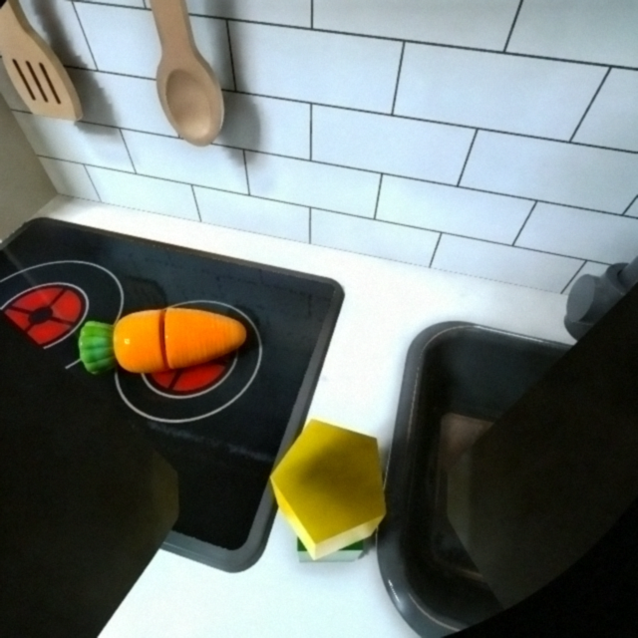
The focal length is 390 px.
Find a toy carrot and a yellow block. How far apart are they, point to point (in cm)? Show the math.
Toy carrot: pixel (194, 329), depth ≈ 22.0 cm
Yellow block: pixel (326, 496), depth ≈ 12.6 cm
Gap in the image plane ≈ 9.0 cm
Depth gap = 22.0 - 12.6 = 9.4 cm
Distance = sqrt(gap in the image plane^2 + depth gap^2) = sqrt(9.0^2 + 9.4^2) = 13.0 cm
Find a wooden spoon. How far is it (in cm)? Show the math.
Pixel: (193, 92)
Edge pixels: (155, 80), (208, 63)
Size in the image = sqrt((208 - 155)^2 + (80 - 63)^2) = 56 px
Actual size ≈ 3.1 cm
Depth = focal length * actual size / size in the image = 390 * 3.1 / 56 = 21.6 cm
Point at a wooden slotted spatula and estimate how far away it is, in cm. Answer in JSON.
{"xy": [34, 76], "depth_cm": 24.7}
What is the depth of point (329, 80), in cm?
22.1
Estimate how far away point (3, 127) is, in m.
0.30
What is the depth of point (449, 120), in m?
0.22
